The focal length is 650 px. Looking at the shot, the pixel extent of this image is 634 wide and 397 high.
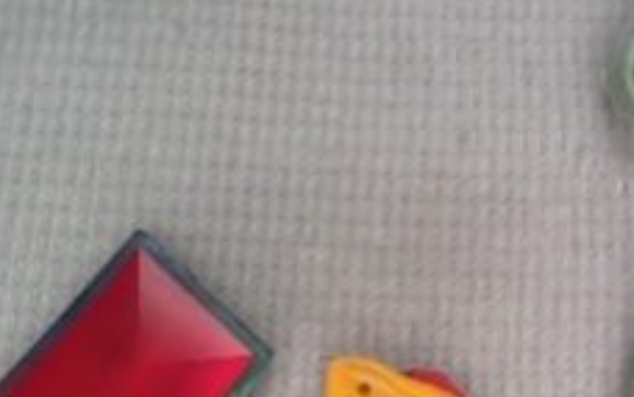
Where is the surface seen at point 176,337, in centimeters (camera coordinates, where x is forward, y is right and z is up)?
(27.0, -5.6, -5.7)

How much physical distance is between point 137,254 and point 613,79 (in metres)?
0.22

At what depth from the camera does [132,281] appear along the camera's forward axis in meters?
0.28

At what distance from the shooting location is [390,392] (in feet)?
0.76

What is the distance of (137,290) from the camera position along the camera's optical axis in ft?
0.91

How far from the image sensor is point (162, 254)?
0.926ft

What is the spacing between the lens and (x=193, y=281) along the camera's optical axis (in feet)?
0.91

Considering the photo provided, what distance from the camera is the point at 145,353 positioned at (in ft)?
0.88

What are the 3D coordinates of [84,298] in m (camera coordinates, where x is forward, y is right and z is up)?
(0.281, -0.094, -0.042)

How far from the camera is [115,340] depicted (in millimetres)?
273

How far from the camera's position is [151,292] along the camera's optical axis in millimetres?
277

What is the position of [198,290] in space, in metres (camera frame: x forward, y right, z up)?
(0.276, -0.048, -0.039)

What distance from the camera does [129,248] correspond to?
28.5cm
